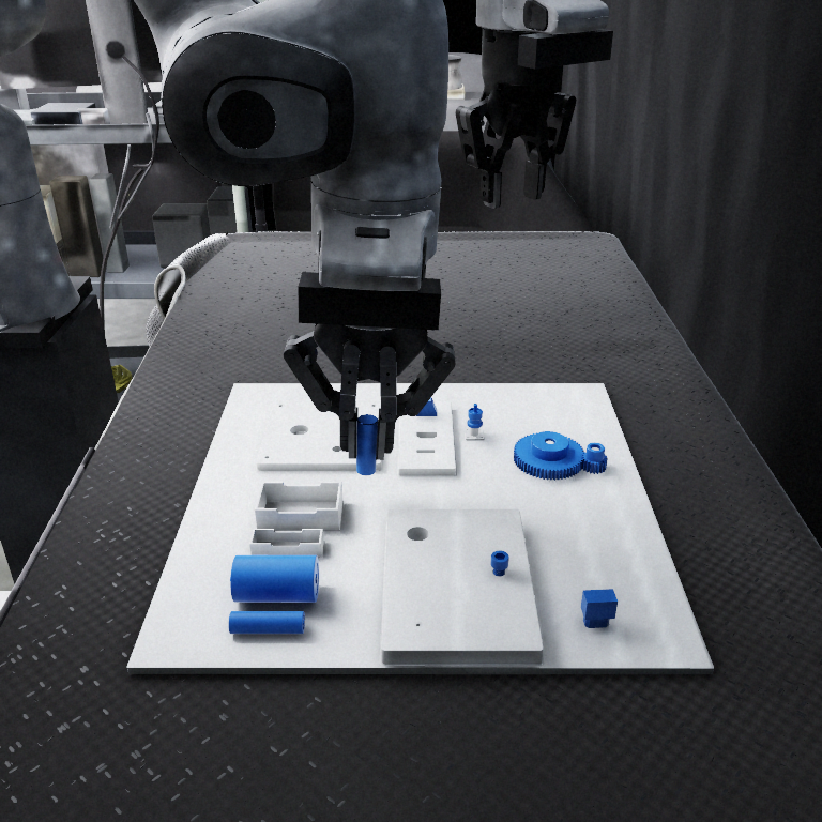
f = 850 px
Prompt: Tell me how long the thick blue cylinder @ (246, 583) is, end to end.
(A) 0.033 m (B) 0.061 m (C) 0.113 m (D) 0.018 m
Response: (B)

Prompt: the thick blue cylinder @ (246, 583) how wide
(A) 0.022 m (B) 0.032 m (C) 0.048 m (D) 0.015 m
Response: (B)

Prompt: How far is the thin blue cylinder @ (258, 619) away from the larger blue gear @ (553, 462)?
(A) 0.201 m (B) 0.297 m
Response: (B)

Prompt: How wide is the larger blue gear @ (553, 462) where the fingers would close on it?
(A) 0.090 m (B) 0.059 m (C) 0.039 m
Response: (B)

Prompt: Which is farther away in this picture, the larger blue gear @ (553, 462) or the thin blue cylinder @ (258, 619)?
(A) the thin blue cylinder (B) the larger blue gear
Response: (B)

